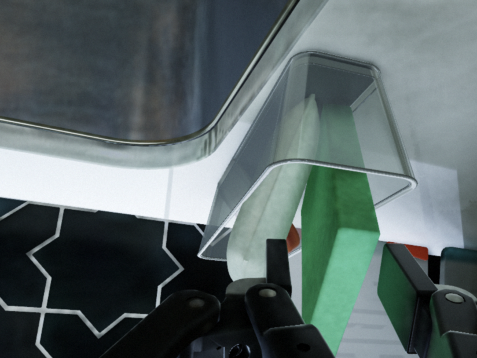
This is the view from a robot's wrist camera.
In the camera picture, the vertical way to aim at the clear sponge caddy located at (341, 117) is up.
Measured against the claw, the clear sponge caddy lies right.
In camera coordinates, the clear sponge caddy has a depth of 20.5 cm.
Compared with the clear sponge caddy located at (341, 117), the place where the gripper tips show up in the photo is lower.
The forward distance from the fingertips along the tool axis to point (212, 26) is 23.7 cm.
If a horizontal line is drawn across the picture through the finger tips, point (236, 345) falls below it.
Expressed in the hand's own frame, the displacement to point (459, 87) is 8.2 cm to the right, 5.6 cm up and 10.1 cm forward.
